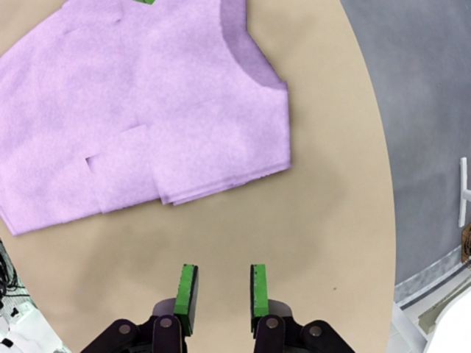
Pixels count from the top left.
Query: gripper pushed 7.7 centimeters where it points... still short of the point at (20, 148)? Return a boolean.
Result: true
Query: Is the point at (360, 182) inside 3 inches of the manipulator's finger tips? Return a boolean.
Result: false
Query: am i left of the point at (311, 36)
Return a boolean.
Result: true
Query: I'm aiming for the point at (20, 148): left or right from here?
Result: left
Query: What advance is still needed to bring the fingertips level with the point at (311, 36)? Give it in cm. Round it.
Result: 14 centimeters
